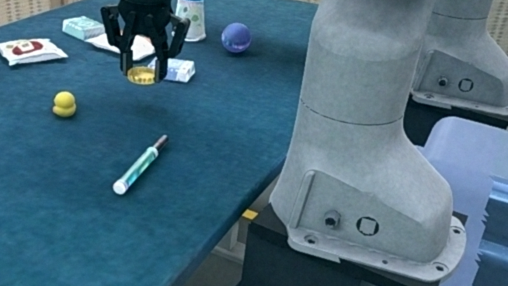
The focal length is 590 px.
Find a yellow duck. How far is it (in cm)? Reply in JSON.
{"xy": [67, 108], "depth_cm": 86.8}
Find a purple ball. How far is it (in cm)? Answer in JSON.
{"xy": [233, 36], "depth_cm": 113.7}
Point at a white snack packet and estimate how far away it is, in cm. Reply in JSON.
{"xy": [43, 48], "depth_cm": 105.3}
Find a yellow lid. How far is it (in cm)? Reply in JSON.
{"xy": [141, 71], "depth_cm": 93.4}
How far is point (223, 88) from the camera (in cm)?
101.5
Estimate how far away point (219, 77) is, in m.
1.059
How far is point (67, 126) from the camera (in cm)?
85.4
